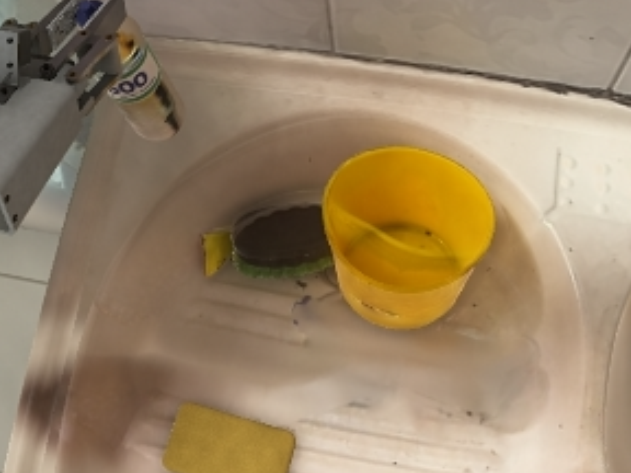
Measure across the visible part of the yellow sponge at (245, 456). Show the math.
True span ≈ 11.6 cm
Edge pixels: (171, 434), (289, 469)
Span in the image = √((289 - 171)² + (469 - 434)²) = 123 px
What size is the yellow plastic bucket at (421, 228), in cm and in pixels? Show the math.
True span ≈ 17.7 cm
Edge pixels: (408, 147), (408, 327)
Span in the image = 327 - 147 = 180 px
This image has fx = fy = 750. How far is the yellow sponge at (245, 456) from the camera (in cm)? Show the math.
Distance from the camera = focal length · true span / span in the image = 750 · 11.6 / 123 = 70.7 cm
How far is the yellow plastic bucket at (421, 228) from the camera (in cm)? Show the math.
Distance from the camera = focal length · true span / span in the image = 750 · 17.7 / 180 = 73.8 cm
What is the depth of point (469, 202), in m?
0.711
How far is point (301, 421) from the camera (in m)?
0.696
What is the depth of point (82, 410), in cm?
67.7
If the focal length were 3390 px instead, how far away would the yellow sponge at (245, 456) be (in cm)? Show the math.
Distance from the camera = focal length · true span / span in the image = 3390 · 11.6 / 123 = 319.7 cm
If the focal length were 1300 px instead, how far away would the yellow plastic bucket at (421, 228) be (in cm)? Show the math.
Distance from the camera = focal length · true span / span in the image = 1300 · 17.7 / 180 = 127.8 cm
